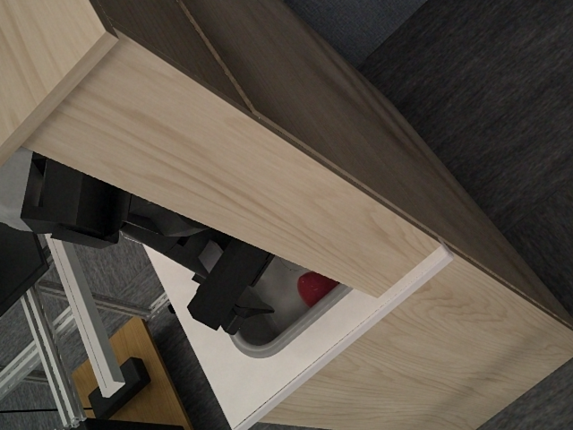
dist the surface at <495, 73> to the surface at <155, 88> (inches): 45.2
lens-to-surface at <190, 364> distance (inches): 64.2
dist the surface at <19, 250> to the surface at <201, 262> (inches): 16.8
